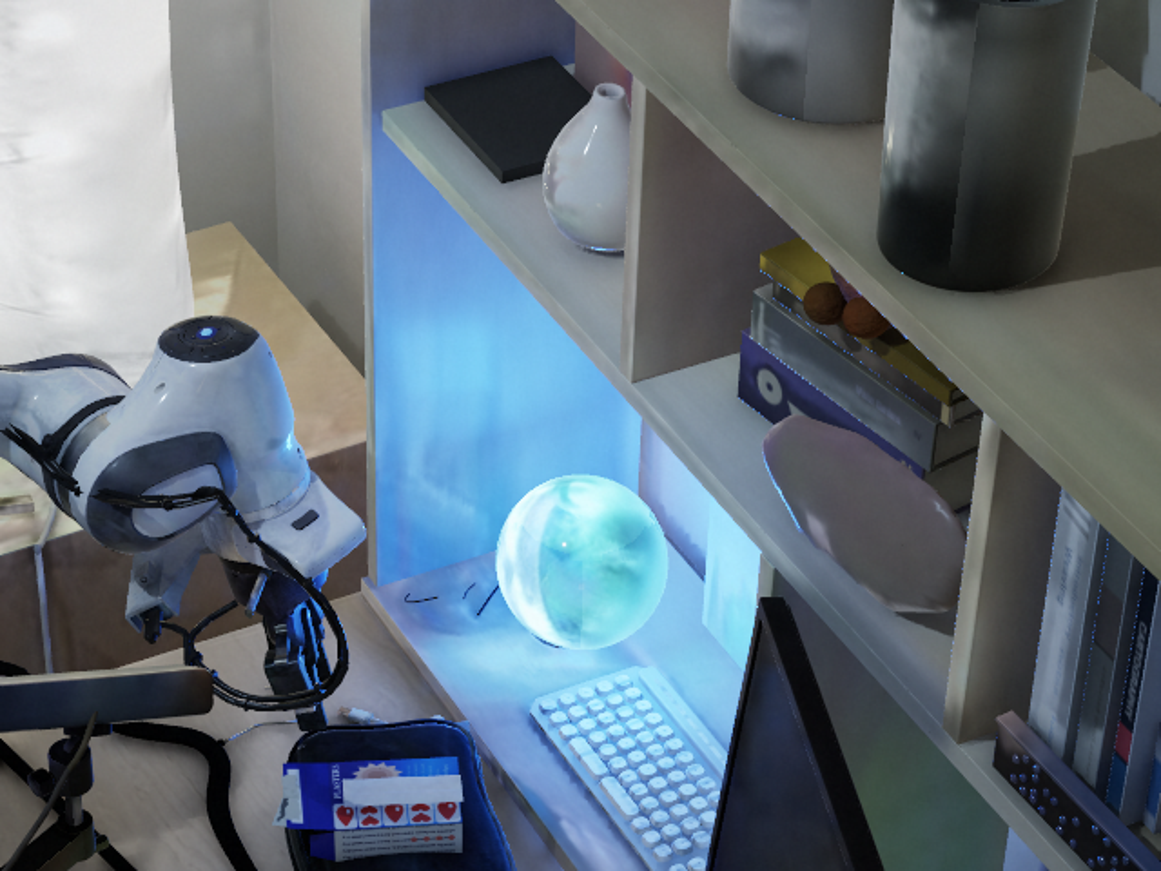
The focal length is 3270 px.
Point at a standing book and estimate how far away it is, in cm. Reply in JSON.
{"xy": [1107, 668], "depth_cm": 183.4}
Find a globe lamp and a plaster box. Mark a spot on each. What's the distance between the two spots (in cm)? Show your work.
Globe lamp: pixel (570, 532), depth ≈ 265.4 cm
Plaster box: pixel (372, 837), depth ≈ 245.7 cm
Gap across the image ≈ 26.8 cm
Depth gap = 265.4 - 245.7 = 19.7 cm
Distance = √(gap across the image² + depth gap²) = √(26.8² + 19.7²) = 33.3 cm
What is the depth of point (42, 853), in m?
2.04
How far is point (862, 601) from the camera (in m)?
2.05
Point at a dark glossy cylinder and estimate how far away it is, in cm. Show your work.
Position in the image: (976, 84)
Edges: (883, 134), (1073, 149)
Size in pixels = √((1073 - 883)² + (149 - 134)²) = 191 px
Actual size ≈ 10.5 cm
Distance from the camera = focal length × actual size / size in pixels = 3270 × 10.5 / 191 = 179.8 cm
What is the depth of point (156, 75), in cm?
279.6
